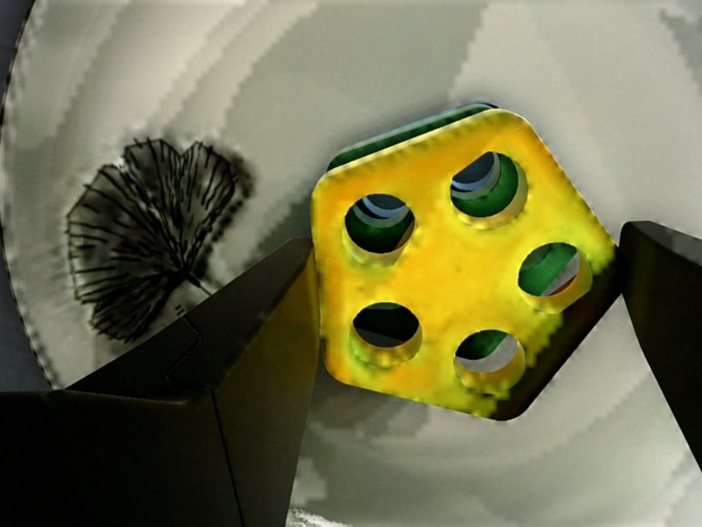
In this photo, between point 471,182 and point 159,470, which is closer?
point 159,470

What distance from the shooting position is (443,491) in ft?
0.528

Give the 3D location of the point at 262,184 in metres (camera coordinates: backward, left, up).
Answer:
(-0.144, 0.020, 0.018)

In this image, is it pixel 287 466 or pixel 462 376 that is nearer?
pixel 287 466

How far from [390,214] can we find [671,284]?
0.212 ft

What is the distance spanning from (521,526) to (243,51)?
0.422ft

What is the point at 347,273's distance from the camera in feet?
0.348

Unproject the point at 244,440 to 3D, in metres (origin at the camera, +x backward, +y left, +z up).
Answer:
(-0.070, 0.012, -0.019)

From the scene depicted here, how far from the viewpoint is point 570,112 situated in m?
0.136

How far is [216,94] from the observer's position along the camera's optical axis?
137 mm

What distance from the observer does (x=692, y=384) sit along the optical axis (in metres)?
0.086

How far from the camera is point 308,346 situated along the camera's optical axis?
97mm

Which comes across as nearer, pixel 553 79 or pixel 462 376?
pixel 462 376

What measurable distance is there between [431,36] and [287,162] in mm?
41

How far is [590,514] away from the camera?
0.504 feet

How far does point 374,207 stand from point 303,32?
0.130 ft

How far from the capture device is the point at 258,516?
0.075m

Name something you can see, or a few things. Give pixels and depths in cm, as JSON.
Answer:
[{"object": "yellow pentagon block", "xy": [485, 293], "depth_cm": 10.6}]
